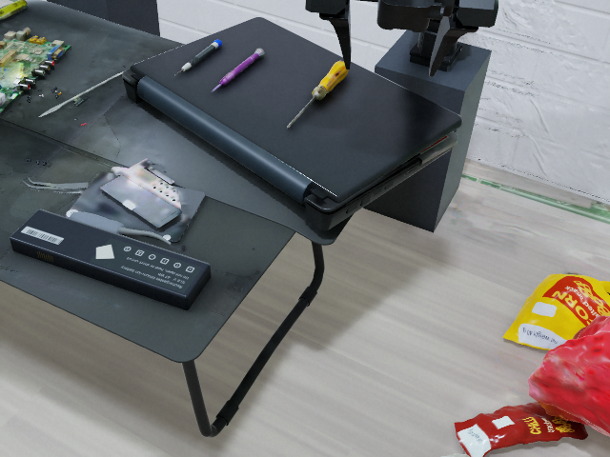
How far would I have to move to get from the silver metal bracket at pixel (147, 200) to pixel (57, 212) in a straight line, in millimeters?
100 millimeters

nearer the camera? pixel (365, 69) or pixel (65, 17)
pixel (365, 69)

need distance the red package at pixel (496, 432) to the black laptop battery at pixel (60, 242)
I need it in millimeters.
567 millimeters

Tell me the distance between the camera and the black laptop battery at pixel (60, 242). I need it in millimeters.
731 millimeters

Depth of the silver metal bracket at pixel (147, 200) from the viewer, in millimeters?
797 millimeters

When you look at this photo, can you tell me which of the two, the large green circuit board at pixel (17, 74) or pixel (226, 126), is positioned farther away from the camera that took it?
the large green circuit board at pixel (17, 74)

